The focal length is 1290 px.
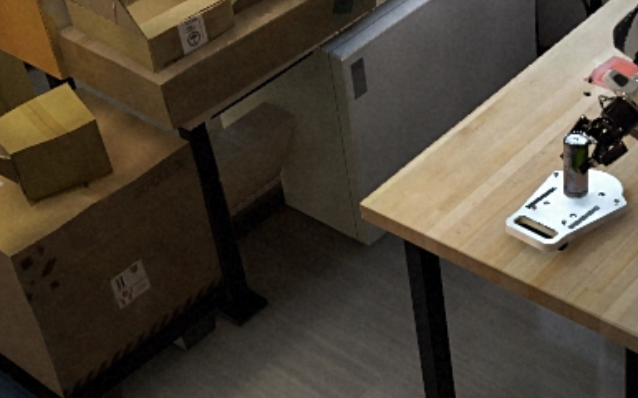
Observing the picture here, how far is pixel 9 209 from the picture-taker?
10.415 ft

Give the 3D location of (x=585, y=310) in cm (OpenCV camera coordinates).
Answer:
(51.1, 21.5, 245.1)

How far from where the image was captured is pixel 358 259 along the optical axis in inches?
149.09

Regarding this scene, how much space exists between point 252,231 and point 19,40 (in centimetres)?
93.0

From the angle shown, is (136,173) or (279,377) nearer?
(136,173)

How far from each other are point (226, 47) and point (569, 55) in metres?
0.841

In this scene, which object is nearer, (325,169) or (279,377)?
(279,377)

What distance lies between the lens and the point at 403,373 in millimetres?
3406

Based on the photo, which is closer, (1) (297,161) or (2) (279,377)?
(2) (279,377)

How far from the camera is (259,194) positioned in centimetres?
393.3

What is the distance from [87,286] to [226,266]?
460 millimetres

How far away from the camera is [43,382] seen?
3.370 m

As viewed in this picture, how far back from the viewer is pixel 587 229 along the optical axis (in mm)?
2600

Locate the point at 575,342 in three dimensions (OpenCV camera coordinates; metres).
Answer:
(0.681, 0.381, 3.396)

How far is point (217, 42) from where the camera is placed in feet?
10.403

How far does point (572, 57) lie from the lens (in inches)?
123.40

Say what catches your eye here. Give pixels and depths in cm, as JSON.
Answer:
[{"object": "silver metal platform", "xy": [555, 224], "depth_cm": 259.8}, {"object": "slim drink can", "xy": [570, 153], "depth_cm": 258.6}, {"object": "large cardboard box", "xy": [116, 282], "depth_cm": 330.0}, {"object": "yellow carton", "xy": [62, 153], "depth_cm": 312.5}]

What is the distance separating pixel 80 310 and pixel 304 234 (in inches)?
34.32
